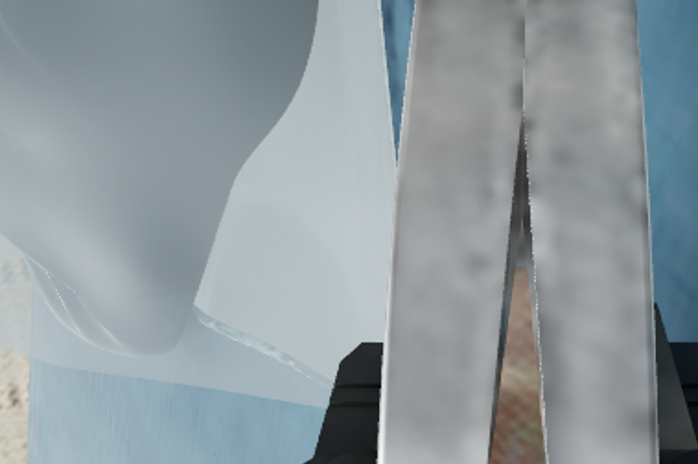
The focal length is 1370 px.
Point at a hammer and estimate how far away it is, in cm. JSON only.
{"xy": [538, 422], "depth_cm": 14.8}
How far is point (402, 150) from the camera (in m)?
0.12
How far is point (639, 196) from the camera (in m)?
0.11
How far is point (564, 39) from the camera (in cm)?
12.1
